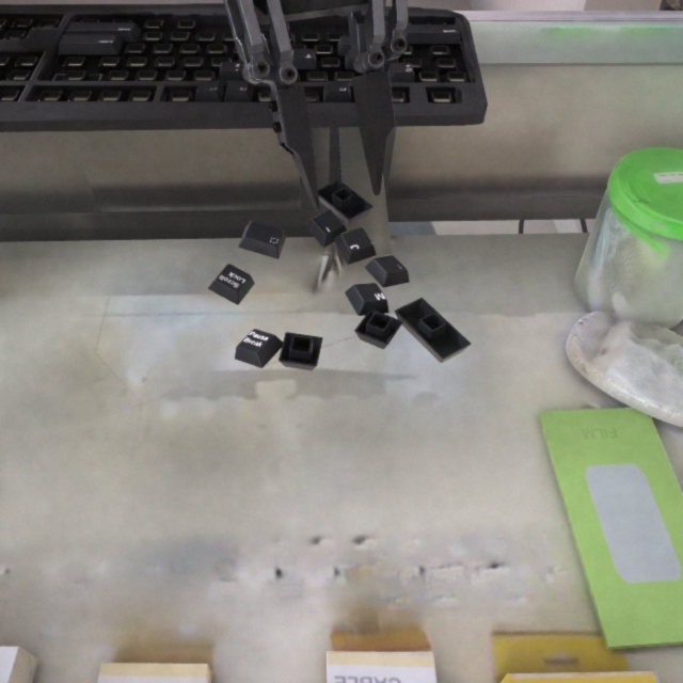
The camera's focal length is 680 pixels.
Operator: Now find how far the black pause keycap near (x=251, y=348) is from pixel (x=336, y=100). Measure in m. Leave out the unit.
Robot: 0.205
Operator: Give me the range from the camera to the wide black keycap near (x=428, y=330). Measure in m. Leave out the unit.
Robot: 0.321
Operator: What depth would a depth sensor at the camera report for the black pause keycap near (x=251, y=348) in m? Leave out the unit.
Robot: 0.313
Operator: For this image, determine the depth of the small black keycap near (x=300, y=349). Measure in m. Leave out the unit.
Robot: 0.320
